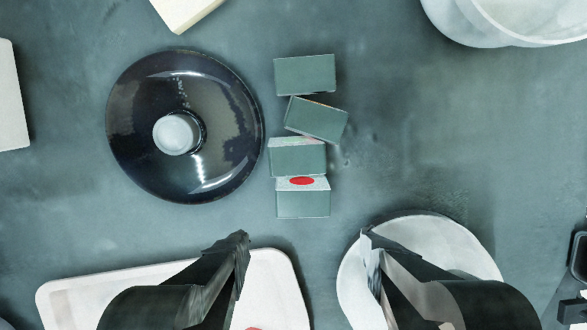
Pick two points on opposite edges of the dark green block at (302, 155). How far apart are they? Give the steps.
Actual size ~ 3.7 cm
Opposite edges: (268, 157), (325, 154)
Size in pixels = sqrt((325 - 268)**2 + (157 - 154)**2) = 57 px
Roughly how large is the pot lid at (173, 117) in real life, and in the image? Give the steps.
Actual size ~ 11.1 cm
Opposite edges: (125, 69), (241, 185)
Size in pixels = sqrt((241 - 125)**2 + (185 - 69)**2) = 164 px
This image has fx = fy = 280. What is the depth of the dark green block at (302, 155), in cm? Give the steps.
Distance from the camera = focal length * actual size / size in pixels = 280 * 3.7 / 57 = 18.2 cm
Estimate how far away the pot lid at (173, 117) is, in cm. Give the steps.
Distance from the camera = focal length * actual size / size in pixels = 280 * 11.1 / 164 = 19.0 cm
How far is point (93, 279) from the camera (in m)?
0.224
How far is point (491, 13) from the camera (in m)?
0.188
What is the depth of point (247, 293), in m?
0.243
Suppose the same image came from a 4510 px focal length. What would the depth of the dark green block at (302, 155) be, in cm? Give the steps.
Distance from the camera = focal length * actual size / size in pixels = 4510 * 3.7 / 57 = 292.8 cm
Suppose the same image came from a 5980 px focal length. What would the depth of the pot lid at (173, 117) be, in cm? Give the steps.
Distance from the camera = focal length * actual size / size in pixels = 5980 * 11.1 / 164 = 404.7 cm
